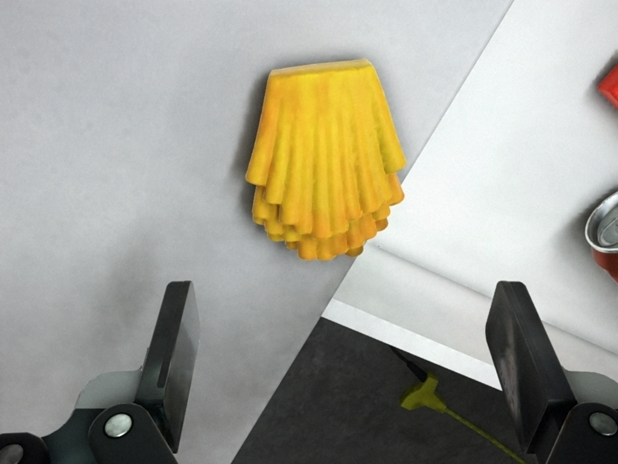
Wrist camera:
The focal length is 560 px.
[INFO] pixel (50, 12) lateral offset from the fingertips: 9 centimeters left
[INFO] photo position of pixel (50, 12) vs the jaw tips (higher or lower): higher
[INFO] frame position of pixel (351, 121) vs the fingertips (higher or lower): higher
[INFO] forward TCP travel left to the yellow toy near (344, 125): 4 centimeters
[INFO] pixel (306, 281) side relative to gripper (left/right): left
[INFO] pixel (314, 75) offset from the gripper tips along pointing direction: 4 centimeters
